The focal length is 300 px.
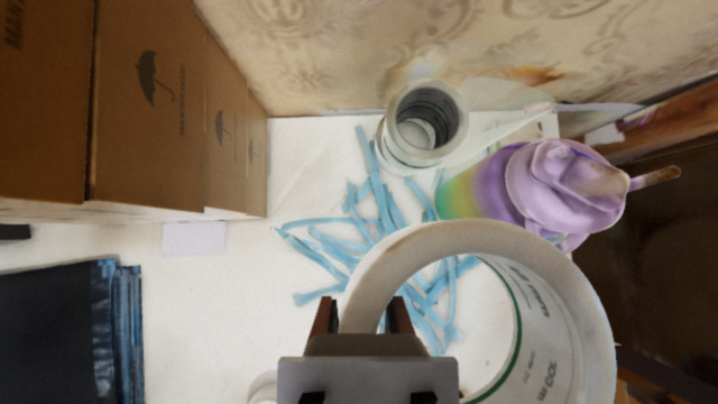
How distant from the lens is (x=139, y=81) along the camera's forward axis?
200 mm

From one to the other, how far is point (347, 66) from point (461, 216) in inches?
9.75

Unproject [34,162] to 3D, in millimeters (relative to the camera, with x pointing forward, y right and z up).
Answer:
(135, -148, 18)

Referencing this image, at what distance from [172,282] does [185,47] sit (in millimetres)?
402

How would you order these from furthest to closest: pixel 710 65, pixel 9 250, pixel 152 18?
pixel 9 250 → pixel 710 65 → pixel 152 18

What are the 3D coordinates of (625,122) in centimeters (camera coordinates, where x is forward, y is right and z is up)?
(58.8, 52.9, 15.7)

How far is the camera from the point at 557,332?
12.2cm

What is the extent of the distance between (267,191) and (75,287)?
350mm

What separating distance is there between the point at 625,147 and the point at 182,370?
916 mm

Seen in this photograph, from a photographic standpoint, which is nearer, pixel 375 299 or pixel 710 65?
pixel 375 299

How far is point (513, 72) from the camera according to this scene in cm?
41.5

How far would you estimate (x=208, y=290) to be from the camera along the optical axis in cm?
50.2

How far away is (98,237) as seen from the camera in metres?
0.51

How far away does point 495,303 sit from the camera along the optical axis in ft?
1.62

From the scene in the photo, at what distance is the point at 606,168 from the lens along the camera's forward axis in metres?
0.22

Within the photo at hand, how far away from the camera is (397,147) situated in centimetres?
38.3

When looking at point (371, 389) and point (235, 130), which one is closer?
point (371, 389)
